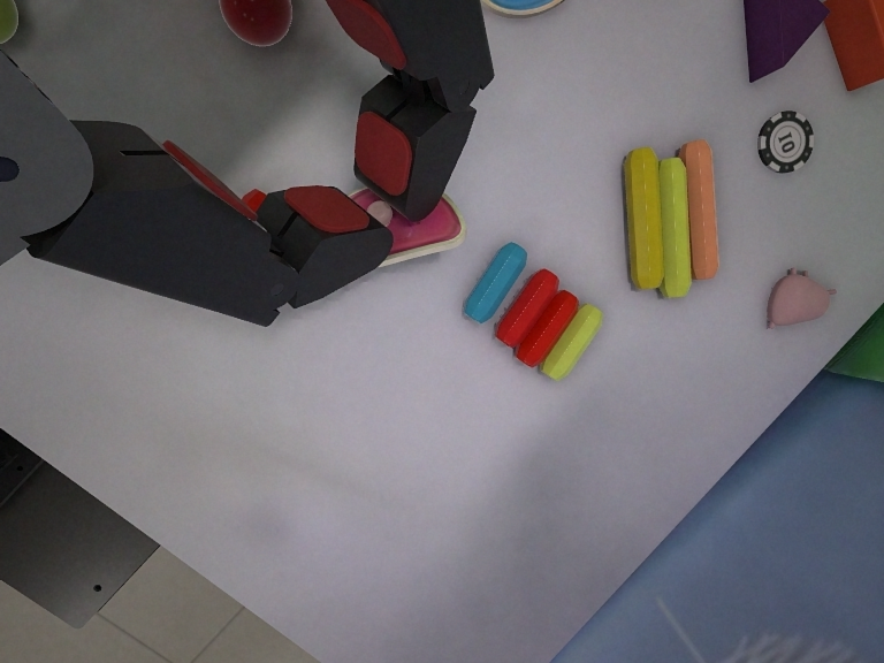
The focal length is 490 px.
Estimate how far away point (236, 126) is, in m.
0.274
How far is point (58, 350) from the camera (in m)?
0.275
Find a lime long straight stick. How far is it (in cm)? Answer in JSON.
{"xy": [675, 253], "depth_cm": 30.1}
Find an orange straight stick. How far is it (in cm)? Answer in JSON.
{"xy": [708, 250], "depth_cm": 30.4}
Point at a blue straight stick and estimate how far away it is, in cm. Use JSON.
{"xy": [500, 280], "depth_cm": 28.7}
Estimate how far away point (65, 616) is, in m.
0.616
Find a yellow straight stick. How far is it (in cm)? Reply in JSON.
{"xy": [650, 250], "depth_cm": 29.8}
